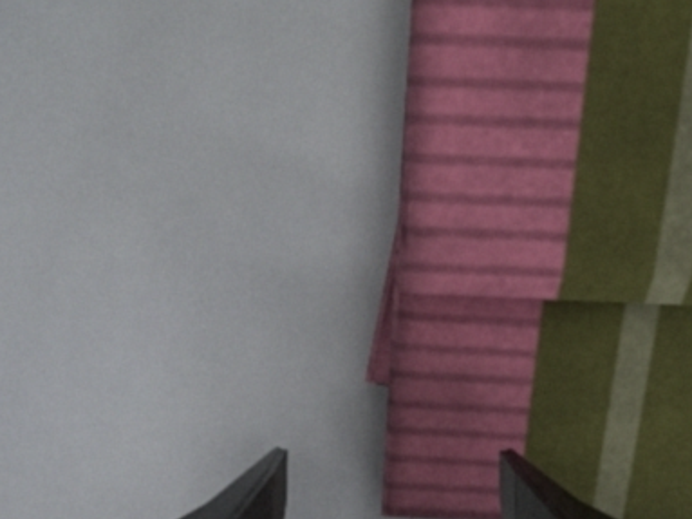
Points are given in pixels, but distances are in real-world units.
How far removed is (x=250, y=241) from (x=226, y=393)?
3.9cm

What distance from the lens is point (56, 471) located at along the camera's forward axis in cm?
13.6

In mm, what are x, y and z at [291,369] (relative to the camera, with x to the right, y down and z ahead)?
(-13, 27, 125)

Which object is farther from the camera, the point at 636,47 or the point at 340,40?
the point at 340,40

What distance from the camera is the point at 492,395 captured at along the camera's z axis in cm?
11.2

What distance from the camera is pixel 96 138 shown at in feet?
0.395

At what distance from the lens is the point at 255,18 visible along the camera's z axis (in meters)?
0.113

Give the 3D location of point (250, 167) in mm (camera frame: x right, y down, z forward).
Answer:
(-21, -21, 118)

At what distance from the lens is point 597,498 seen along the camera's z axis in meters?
0.114

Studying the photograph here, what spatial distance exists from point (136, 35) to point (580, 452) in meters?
0.137

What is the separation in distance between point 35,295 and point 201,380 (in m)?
0.044

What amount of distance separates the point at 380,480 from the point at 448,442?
0.025m

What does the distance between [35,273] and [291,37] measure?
82mm

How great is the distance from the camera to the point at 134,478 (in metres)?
0.134

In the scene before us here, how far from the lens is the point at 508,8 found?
91 millimetres

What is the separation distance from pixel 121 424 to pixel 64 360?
2.1 centimetres

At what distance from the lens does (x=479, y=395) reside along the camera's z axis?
0.113 meters

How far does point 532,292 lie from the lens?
0.101 m

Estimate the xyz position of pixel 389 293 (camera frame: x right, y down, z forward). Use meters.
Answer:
(0.010, 0.008, 0.115)

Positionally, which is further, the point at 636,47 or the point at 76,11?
the point at 76,11
